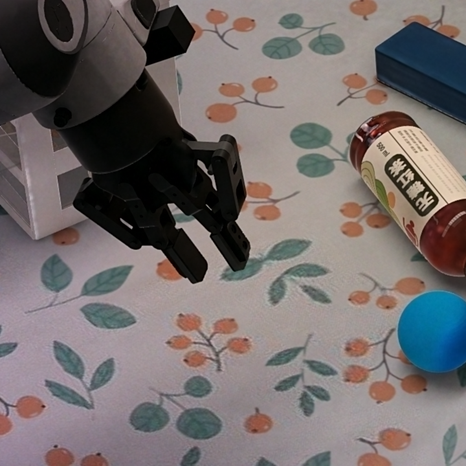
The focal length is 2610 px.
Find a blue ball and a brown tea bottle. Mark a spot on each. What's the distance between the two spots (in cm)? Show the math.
Blue ball: pixel (444, 343), depth: about 198.7 cm
Brown tea bottle: pixel (406, 183), depth: about 211.1 cm
Difference across the image: about 12.8 cm
Depth difference = 211.1 - 198.7 = 12.4 cm
Total distance = sqrt(difference across the image^2 + depth difference^2) = sqrt(12.8^2 + 12.4^2) = 17.8 cm
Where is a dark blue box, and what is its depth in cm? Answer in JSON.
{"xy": [448, 61], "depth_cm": 226.5}
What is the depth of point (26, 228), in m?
2.157
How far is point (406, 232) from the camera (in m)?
2.113
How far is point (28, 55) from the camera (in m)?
1.631
